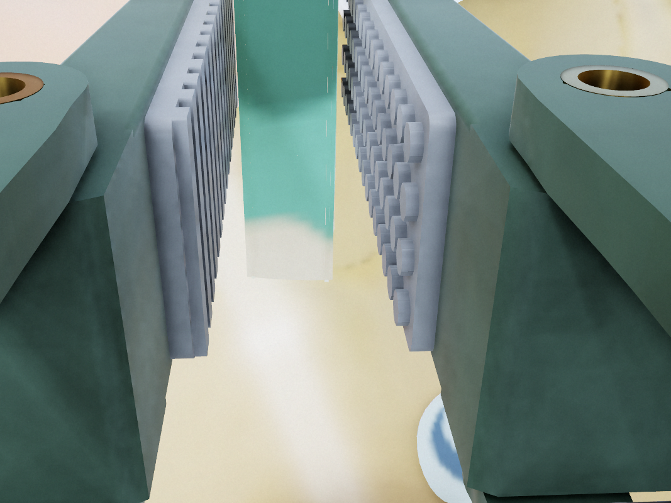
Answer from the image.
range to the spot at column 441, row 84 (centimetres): 6.1
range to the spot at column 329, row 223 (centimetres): 10.6
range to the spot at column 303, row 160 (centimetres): 10.1
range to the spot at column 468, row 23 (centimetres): 7.6
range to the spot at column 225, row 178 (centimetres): 9.1
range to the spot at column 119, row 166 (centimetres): 4.5
